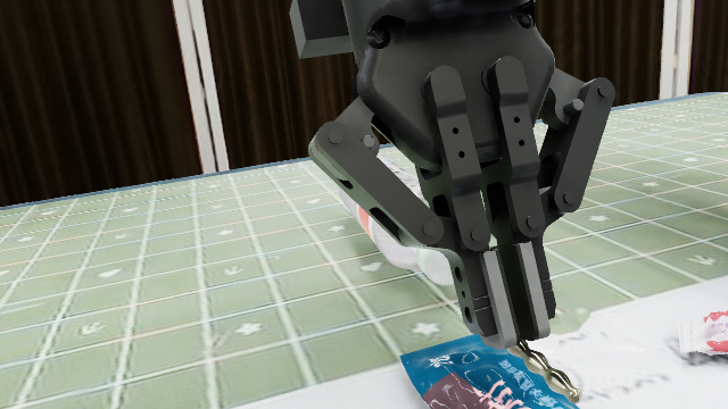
Input: What distance separates the red packaged snack at (701, 334) from the spot at (224, 202)? Report lengths in cm. No need to be exact.
Output: 48 cm
Input: Find which of the red packaged snack at (701, 334) and the spot at (0, 257) lies farther from the camera.
Output: the spot at (0, 257)
Input: How far does the spot at (436, 92) lie from the point of view of this shot? Report lengths in cm. No need to be exact.
Output: 21 cm
Input: How far off is the spot at (704, 201) from whoever took this picture? Report lengths in cm. No need to be exact.
Output: 47 cm
